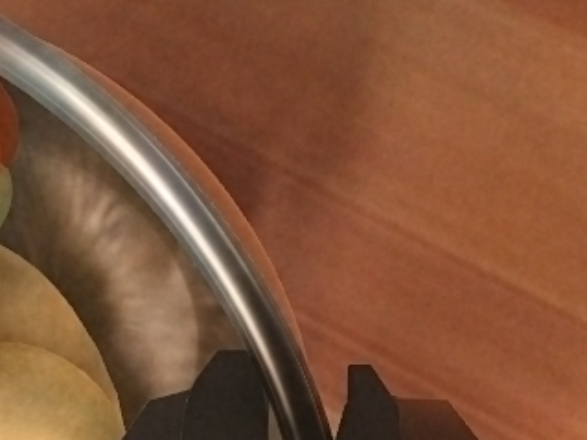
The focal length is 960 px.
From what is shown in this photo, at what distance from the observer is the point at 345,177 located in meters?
0.117

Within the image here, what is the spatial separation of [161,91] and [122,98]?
0.129 ft

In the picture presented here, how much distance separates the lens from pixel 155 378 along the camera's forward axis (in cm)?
11.9

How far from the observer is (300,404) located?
0.075 meters

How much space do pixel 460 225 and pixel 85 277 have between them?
4.5cm

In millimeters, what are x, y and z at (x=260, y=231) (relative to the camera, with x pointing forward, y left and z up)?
(124, 4, -1)

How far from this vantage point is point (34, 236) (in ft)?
0.385

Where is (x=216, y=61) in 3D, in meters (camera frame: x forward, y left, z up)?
(0.118, 0.009, 0.019)

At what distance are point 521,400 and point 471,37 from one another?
0.148 feet

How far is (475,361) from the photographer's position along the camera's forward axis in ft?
0.391

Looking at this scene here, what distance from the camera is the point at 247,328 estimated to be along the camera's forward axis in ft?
0.242

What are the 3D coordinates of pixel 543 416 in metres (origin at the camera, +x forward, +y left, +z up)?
(0.118, -0.031, -0.024)

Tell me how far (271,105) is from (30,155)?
0.029 meters

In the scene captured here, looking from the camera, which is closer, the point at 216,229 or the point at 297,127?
the point at 216,229

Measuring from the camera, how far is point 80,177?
0.111 m

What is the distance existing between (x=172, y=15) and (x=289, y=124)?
20mm

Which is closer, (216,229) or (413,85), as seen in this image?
(216,229)

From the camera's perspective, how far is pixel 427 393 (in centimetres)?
12.4

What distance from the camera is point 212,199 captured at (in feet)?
0.269
